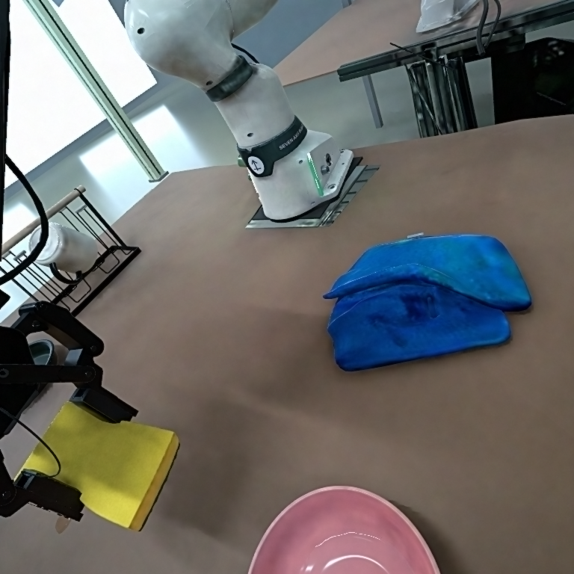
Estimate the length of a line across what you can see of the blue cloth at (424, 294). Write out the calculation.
Physical span ≈ 21.2 cm
Endpoints: (332, 313), (522, 276)
Span in the image = √((522 − 332)² + (313 − 276)²) = 194 px
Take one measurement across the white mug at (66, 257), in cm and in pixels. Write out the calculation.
Physical span ≈ 10.6 cm
Endpoints: (58, 279), (76, 231)
Span in the image = √((76 − 58)² + (279 − 231)²) = 51 px
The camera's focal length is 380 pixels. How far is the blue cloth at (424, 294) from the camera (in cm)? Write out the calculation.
Distance = focal length × physical span ÷ span in the image = 380 × 21.2 ÷ 194 = 41.5 cm
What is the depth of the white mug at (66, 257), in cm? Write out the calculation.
Distance = focal length × physical span ÷ span in the image = 380 × 10.6 ÷ 51 = 79.0 cm
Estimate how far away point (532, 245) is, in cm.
45.1
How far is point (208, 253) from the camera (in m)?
0.765
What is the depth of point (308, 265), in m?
0.602
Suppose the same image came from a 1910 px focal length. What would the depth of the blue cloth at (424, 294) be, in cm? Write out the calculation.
Distance = focal length × physical span ÷ span in the image = 1910 × 21.2 ÷ 194 = 208.7 cm
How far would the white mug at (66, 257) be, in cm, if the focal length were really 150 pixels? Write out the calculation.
Distance = focal length × physical span ÷ span in the image = 150 × 10.6 ÷ 51 = 31.2 cm
